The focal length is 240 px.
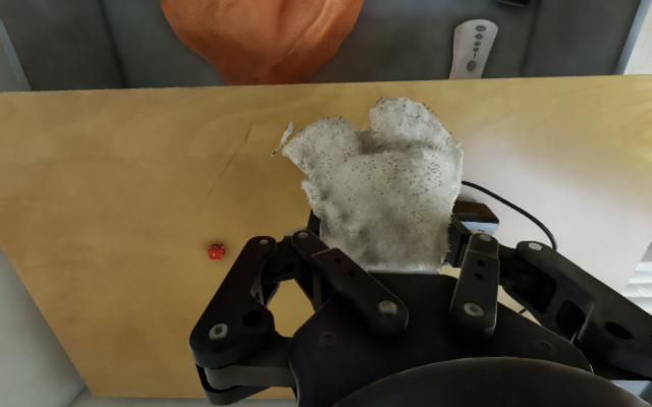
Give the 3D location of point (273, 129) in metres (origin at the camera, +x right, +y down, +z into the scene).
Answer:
(-0.054, -0.075, 0.246)

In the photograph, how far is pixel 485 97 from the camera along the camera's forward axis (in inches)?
9.07

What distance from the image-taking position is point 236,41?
0.985ft

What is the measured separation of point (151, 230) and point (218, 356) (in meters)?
0.293

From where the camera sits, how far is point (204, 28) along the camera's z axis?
1.000 ft

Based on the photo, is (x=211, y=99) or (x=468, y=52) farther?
(x=468, y=52)

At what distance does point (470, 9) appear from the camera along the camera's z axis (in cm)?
39.1

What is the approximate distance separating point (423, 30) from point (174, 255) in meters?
0.514

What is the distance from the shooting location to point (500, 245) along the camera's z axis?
4.69 inches

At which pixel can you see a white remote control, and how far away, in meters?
(466,66), 0.392 meters

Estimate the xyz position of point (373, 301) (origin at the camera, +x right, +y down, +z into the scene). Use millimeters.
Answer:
(15, 30, 74)

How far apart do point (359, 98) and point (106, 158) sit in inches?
10.89

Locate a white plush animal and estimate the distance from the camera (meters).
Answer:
[380, 173], 0.119 meters

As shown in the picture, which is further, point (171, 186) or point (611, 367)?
point (171, 186)

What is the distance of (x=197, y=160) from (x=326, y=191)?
0.195 metres

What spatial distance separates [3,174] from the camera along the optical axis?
27.0cm

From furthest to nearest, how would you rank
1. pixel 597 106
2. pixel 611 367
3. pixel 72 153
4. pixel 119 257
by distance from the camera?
pixel 119 257 > pixel 72 153 > pixel 597 106 > pixel 611 367

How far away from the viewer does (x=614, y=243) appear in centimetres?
28.7

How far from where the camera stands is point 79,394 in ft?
1.533
